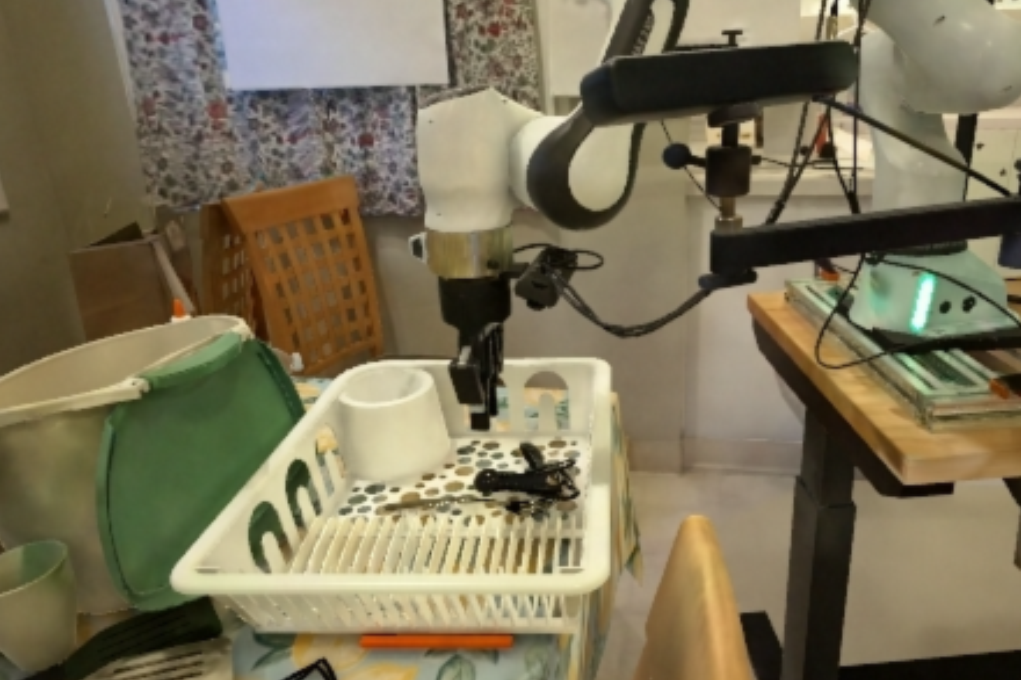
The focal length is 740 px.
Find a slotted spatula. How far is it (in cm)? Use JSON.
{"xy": [133, 676], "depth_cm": 61.1}
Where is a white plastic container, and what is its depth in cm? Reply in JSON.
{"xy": [404, 435], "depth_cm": 88.8}
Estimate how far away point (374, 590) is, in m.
0.56
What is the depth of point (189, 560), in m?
0.59
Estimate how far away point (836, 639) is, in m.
1.19
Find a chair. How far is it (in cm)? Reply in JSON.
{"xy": [699, 632], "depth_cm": 38.9}
